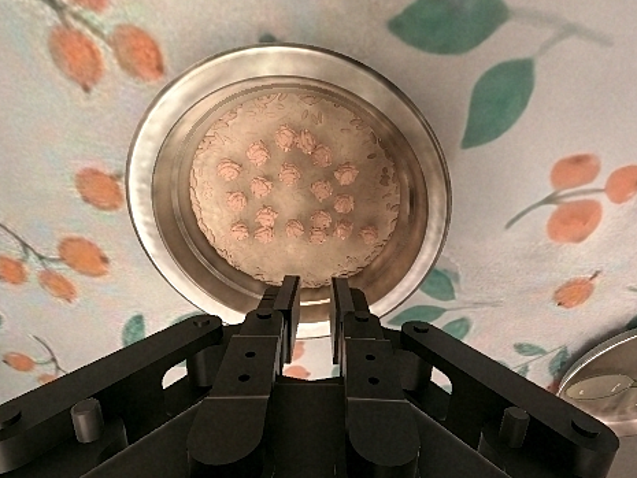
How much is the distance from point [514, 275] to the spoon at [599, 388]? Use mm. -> 145
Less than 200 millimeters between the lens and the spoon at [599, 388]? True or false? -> False.
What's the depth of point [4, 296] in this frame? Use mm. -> 228
